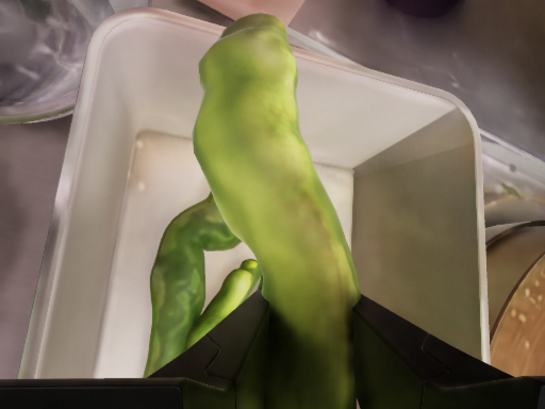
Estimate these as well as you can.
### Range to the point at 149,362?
About 10.3 in.

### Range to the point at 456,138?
About 10.1 in.

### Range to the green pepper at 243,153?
About 3.6 in.

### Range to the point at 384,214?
About 12.4 in.

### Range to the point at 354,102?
About 10.0 in.

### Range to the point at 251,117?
About 3.7 in.

